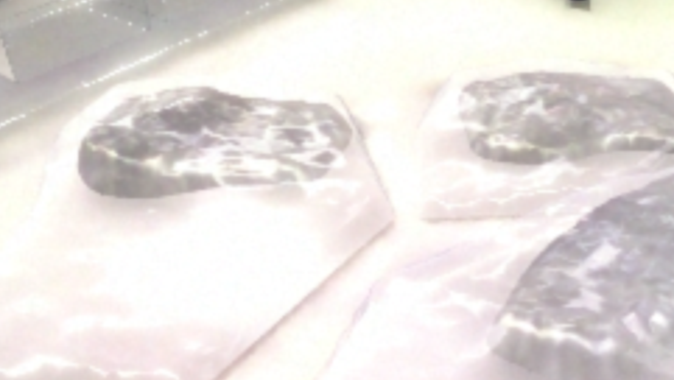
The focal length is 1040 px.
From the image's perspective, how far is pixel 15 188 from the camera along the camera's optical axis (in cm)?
29.4

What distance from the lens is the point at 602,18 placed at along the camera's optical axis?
0.357m

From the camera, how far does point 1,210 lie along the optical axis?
11.22 inches

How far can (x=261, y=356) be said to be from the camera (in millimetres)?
225

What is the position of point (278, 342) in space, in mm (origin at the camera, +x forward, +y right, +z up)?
(228, -13, -33)

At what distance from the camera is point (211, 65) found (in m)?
0.350

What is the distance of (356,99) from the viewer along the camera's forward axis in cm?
32.1

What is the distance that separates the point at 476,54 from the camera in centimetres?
34.1

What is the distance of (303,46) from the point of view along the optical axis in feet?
1.173

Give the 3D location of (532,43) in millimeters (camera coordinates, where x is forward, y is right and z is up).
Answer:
(344, 66, 49)

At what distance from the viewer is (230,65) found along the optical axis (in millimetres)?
349
